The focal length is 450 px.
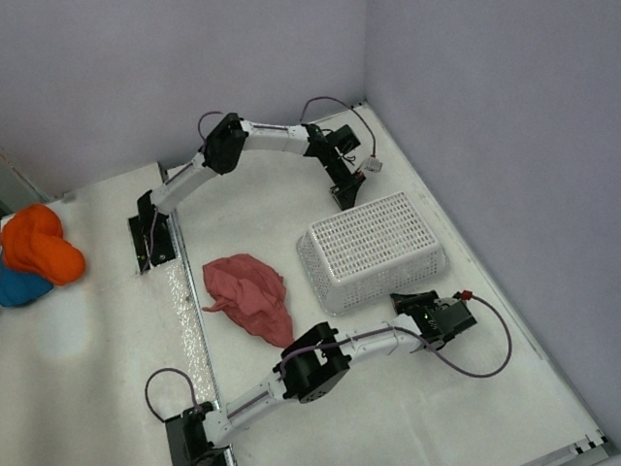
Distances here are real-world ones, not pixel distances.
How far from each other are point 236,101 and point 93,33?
43.5cm

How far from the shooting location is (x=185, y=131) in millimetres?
1391

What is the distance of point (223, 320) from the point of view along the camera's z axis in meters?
1.134

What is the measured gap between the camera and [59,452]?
3.231 ft

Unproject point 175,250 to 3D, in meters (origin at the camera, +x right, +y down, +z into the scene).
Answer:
(-0.389, 0.051, 1.268)

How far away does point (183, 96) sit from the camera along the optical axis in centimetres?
129.1

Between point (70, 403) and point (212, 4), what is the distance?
103.6 centimetres

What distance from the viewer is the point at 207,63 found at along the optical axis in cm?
123.8

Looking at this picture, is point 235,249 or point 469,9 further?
point 235,249

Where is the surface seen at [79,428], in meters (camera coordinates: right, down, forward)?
(-0.534, 0.450, 1.010)

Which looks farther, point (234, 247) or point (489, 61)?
point (234, 247)

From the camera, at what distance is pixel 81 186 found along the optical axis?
140.7cm

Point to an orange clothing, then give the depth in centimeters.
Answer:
[30, 249], 118.3 centimeters

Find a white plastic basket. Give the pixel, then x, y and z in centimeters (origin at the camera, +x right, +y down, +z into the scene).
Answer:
[330,308], at (4.9, 18.7, 111.1)

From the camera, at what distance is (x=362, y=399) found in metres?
1.004

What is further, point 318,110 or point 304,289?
point 318,110

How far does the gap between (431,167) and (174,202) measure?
71.0cm

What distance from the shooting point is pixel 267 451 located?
37.82 inches

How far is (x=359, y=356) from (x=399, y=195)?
1.859 feet

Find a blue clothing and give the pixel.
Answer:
(18, 285)
